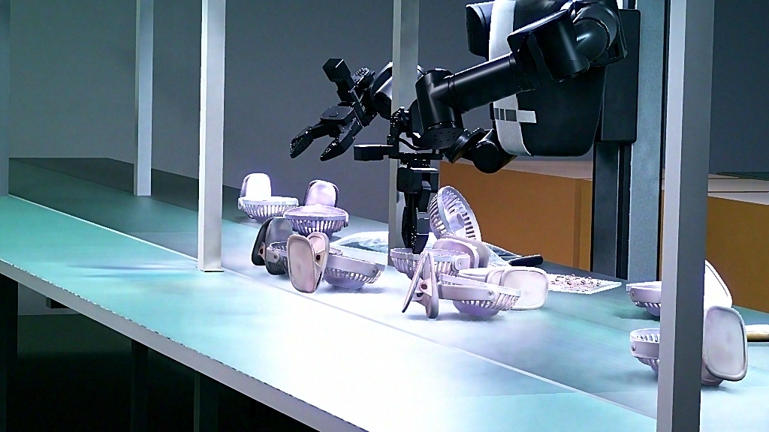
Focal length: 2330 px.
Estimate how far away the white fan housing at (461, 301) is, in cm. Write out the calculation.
Actual span ≈ 15.9 cm
Edge pixels: (411, 280), (494, 315)
Apparent span = √((494 - 411)² + (315 - 280)²) = 90 px
Distance from the camera = focal length · actual span / apparent span = 2330 · 15.9 / 90 = 411.6 cm
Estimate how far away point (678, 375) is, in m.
2.930
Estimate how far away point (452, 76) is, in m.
4.403
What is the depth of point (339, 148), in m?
5.129
